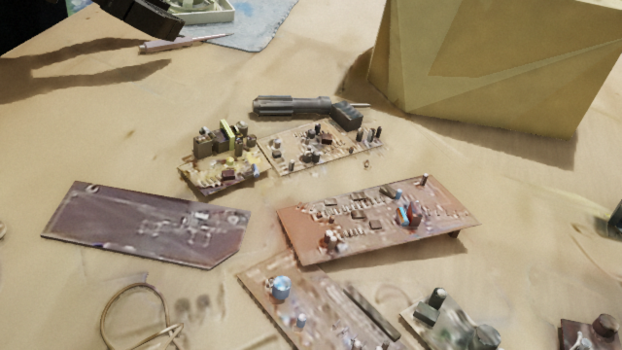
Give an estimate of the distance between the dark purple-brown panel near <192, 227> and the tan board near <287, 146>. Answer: 0.137 m
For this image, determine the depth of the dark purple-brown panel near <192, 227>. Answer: 0.411 m
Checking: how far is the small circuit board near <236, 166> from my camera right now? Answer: 0.468 m
